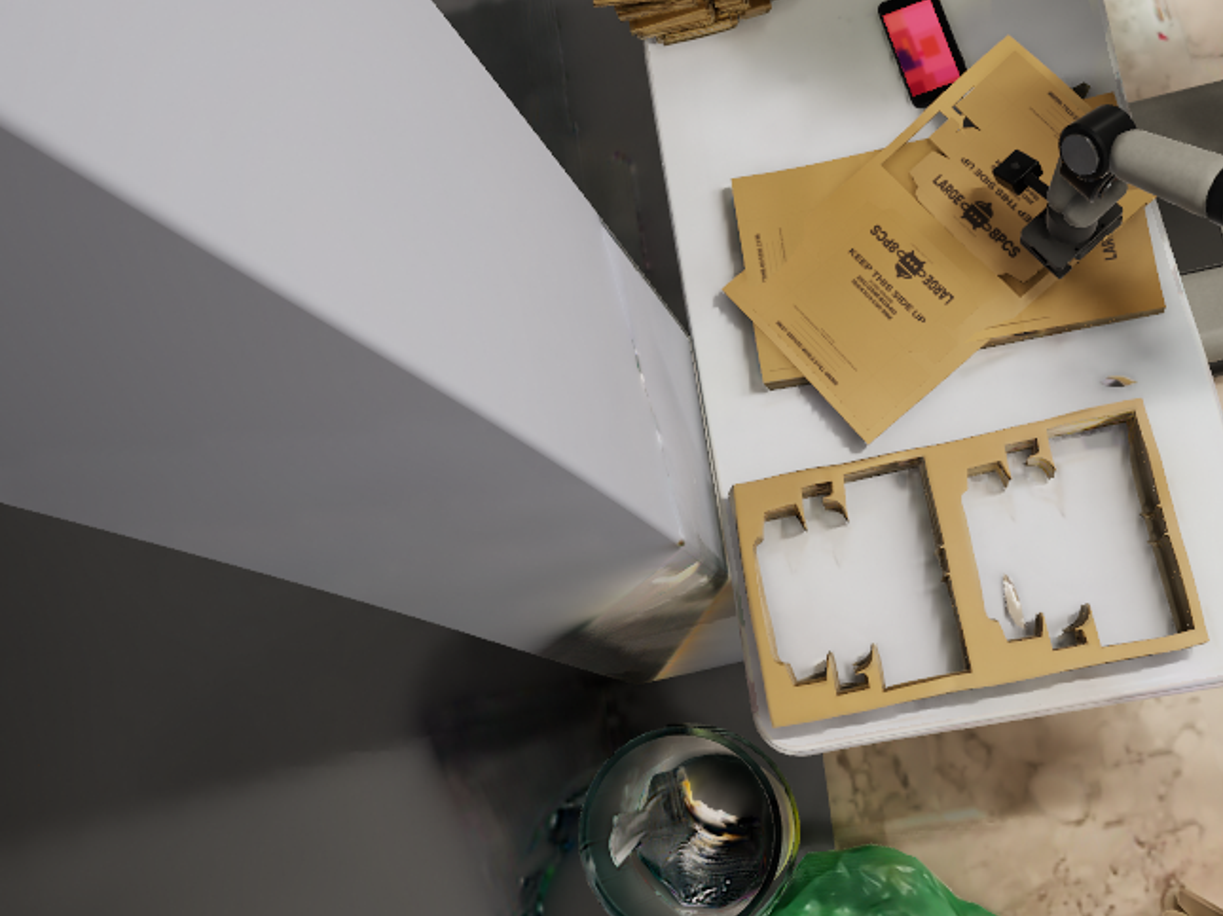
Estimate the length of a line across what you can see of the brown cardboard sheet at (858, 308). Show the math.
Real size ≈ 21.9 cm
Endpoints: (802, 362), (928, 242)
Size in pixels = √((928 - 802)² + (362 - 242)²) = 174 px
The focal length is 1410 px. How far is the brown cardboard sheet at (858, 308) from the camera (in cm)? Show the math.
Distance = focal length · real size / size in pixels = 1410 · 21.9 / 174 = 177.5 cm
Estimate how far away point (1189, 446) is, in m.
1.663
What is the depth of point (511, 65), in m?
2.883
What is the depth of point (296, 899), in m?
2.501
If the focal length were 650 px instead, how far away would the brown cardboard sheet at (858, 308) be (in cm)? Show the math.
Distance = focal length · real size / size in pixels = 650 · 21.9 / 174 = 81.8 cm
